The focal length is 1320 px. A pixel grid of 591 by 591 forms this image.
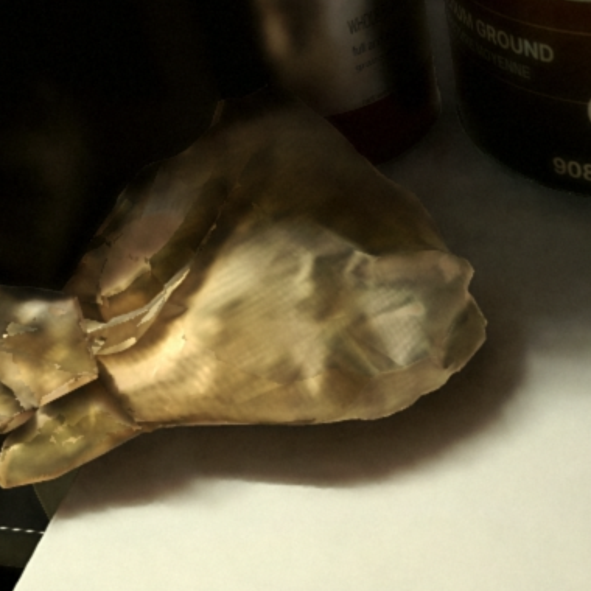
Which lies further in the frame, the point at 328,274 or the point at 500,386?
the point at 500,386

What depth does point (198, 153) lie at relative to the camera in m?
0.432

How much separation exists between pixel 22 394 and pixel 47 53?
4.41 inches

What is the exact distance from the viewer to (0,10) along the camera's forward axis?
39.3cm

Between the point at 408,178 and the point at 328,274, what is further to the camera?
the point at 408,178

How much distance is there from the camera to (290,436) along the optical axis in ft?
1.358

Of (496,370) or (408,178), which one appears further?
(408,178)

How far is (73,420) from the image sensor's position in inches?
15.31

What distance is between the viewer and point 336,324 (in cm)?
37.9

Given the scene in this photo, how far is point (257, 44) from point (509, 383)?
0.154 m

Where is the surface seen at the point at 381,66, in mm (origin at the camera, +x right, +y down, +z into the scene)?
(32, -84, 482)

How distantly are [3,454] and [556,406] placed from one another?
16.6cm

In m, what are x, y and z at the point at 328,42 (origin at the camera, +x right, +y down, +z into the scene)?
(0.012, -0.090, 0.467)

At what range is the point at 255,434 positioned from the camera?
0.417 metres

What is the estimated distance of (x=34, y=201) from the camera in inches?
16.46

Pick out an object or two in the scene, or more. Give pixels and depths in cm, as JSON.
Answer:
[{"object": "crumpled brown bag", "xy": [262, 235], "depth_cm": 39.3}]

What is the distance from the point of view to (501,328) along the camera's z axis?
43.1 cm

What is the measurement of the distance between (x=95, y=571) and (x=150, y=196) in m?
0.118
